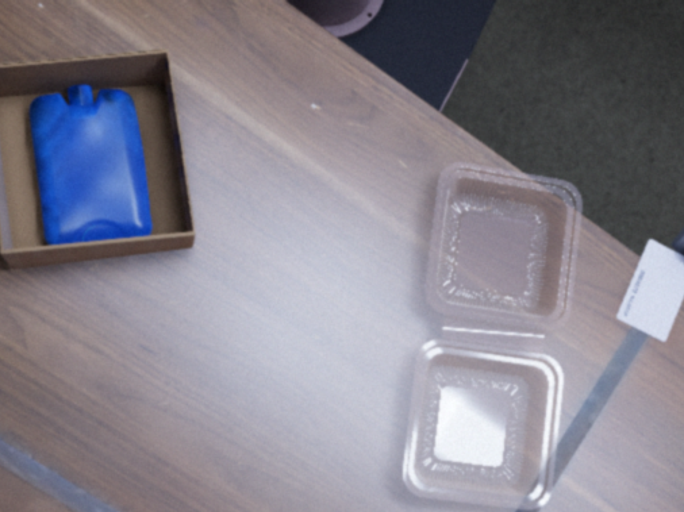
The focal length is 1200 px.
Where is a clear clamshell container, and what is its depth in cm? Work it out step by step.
Location: (481, 455)
Opposite edges: (474, 503), (514, 171)
Size in the image = sqrt((514 - 474)**2 + (503 - 171)**2) = 334 px
Real size ~ 29.9 cm
Distance from the camera = focal length * real size / size in the image = 1200 * 29.9 / 334 = 107.4 cm
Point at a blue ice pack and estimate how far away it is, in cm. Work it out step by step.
Location: (103, 196)
Opposite edges: (36, 170), (143, 156)
Size in the image = sqrt((143 - 36)**2 + (170 - 156)**2) = 108 px
Real size ~ 8.8 cm
Distance from the camera = focal length * real size / size in the image = 1200 * 8.8 / 108 = 97.8 cm
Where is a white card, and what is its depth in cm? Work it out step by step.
Location: (664, 266)
Opposite edges: (640, 330), (673, 251)
Size in the image = sqrt((673 - 640)**2 + (330 - 251)**2) = 86 px
Real size ~ 8.5 cm
Distance from the camera = focal length * real size / size in the image = 1200 * 8.5 / 86 = 118.6 cm
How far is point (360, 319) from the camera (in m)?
1.084
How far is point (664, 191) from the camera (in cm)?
211.2
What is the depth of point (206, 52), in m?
1.080
